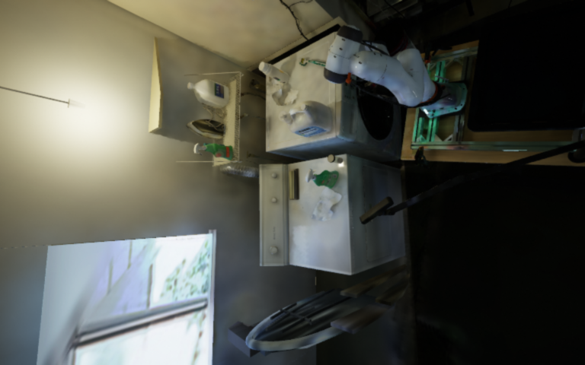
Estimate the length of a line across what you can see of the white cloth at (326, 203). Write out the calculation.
True span ≈ 22.5 cm
Edges: (318, 220), (333, 190)
Apparent span = √((333 − 318)² + (220 − 190)²) = 34 px
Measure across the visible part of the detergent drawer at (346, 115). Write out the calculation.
True span ≈ 23.6 cm
Edges: (346, 101), (346, 140)
Apparent span = 140 − 101 = 39 px
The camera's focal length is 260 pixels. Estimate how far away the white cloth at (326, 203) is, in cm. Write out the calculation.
Distance from the camera = focal length × true span ÷ apparent span = 260 × 22.5 ÷ 34 = 172.1 cm
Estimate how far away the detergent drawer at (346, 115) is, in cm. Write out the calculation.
Distance from the camera = focal length × true span ÷ apparent span = 260 × 23.6 ÷ 39 = 157.3 cm
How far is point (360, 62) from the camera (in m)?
0.991
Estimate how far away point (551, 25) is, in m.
0.987
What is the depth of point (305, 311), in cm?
172.7
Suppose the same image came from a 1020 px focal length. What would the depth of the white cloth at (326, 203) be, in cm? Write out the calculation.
Distance from the camera = focal length × true span ÷ apparent span = 1020 × 22.5 ÷ 34 = 675.0 cm
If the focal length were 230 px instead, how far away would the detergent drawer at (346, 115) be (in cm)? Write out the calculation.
Distance from the camera = focal length × true span ÷ apparent span = 230 × 23.6 ÷ 39 = 139.2 cm
